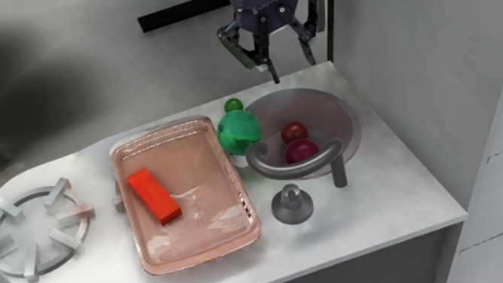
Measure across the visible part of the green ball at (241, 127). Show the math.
Real size ≈ 5.7 cm
Opposite edges: (222, 147), (254, 115)
Apparent size = sqrt((254 - 222)^2 + (147 - 115)^2) = 45 px
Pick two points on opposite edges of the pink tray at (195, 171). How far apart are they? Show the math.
Real size ≈ 14.6 cm
Opposite edges: (127, 212), (238, 175)
Apparent size = sqrt((238 - 127)^2 + (212 - 175)^2) = 117 px
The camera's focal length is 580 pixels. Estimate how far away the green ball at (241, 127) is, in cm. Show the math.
Depth = focal length * real size / apparent size = 580 * 5.7 / 45 = 73.5 cm
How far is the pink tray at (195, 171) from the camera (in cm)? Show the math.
Depth = focal length * real size / apparent size = 580 * 14.6 / 117 = 72.4 cm
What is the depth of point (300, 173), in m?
0.63
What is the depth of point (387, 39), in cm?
70.0
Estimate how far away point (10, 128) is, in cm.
167.8
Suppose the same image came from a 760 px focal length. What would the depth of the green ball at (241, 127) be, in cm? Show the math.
Depth = focal length * real size / apparent size = 760 * 5.7 / 45 = 96.3 cm
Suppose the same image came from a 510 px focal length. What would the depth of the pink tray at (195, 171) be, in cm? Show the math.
Depth = focal length * real size / apparent size = 510 * 14.6 / 117 = 63.6 cm
